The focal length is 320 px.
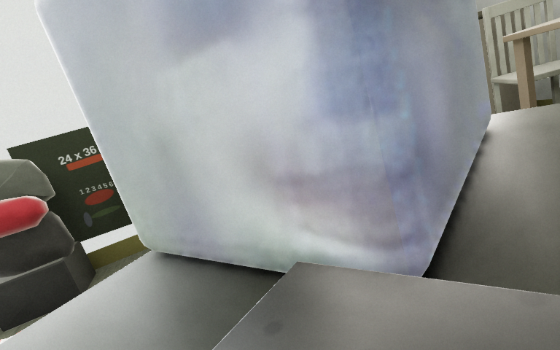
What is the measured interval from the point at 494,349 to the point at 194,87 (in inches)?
4.04

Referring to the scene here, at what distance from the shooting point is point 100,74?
0.454ft

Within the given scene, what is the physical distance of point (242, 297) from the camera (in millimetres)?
119

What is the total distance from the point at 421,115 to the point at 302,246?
5.5cm

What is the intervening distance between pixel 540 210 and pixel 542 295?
66mm

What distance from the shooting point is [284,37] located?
79 mm

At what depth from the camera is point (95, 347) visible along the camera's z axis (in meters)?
0.117

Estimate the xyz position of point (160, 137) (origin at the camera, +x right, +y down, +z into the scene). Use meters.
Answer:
(-0.049, -0.015, 0.129)

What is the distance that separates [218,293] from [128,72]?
9.5 centimetres

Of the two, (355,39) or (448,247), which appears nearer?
(355,39)

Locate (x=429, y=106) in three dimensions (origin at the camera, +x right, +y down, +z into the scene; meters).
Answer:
(0.048, -0.022, 0.102)

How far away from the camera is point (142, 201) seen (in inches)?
6.34

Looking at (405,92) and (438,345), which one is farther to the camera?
(405,92)

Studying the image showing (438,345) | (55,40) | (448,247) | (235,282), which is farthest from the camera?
(55,40)

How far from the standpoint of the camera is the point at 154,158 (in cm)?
13.8

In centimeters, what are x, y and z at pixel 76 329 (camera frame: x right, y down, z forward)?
(-8.6, 6.5, 13.3)

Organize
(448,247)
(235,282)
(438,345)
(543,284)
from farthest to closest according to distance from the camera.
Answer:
(235,282)
(448,247)
(543,284)
(438,345)

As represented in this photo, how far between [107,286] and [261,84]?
142 mm

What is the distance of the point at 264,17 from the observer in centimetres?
8.0

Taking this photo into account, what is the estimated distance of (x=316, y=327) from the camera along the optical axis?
0.246 feet

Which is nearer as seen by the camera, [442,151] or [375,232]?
[375,232]

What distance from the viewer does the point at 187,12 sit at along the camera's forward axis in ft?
0.310

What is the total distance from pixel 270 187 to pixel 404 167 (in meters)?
0.041
